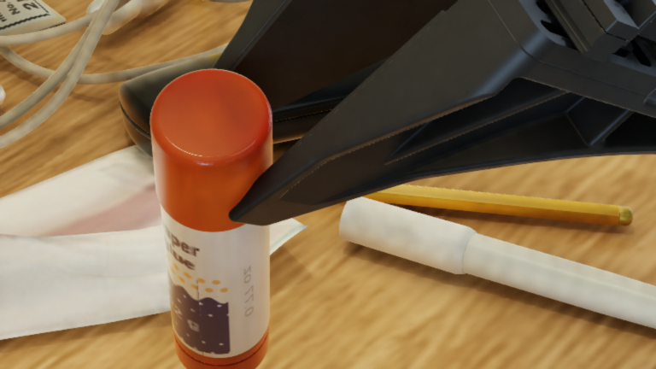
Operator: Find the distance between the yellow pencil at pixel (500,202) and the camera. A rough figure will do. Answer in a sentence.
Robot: The camera is 60 cm from the yellow pencil at pixel (500,202).
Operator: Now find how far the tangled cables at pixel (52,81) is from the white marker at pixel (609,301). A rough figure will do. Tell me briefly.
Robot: 22 cm
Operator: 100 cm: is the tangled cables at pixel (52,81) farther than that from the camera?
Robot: no
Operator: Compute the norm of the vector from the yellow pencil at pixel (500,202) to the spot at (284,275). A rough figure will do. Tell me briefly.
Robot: Straight line: 8 cm.
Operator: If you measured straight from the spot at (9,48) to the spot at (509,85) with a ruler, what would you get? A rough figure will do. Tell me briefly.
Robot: Around 39 cm.
